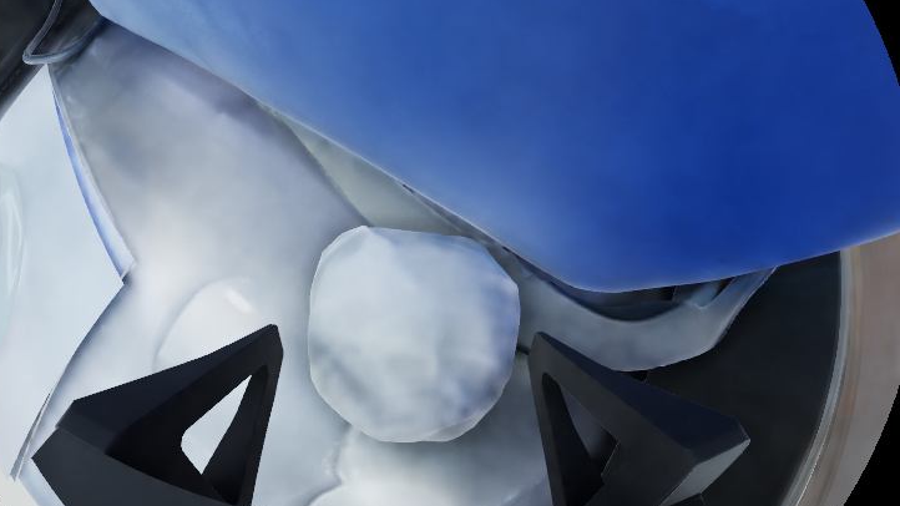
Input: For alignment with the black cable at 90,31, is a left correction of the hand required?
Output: Yes
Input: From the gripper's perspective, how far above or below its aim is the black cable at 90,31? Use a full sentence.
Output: From the hand camera's perspective, the black cable at 90,31 is offset from the gripper centerline by 18.0 centimeters up.
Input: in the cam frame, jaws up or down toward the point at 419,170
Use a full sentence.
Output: In my own camera frame, to point at the point at 419,170 I have to go up.
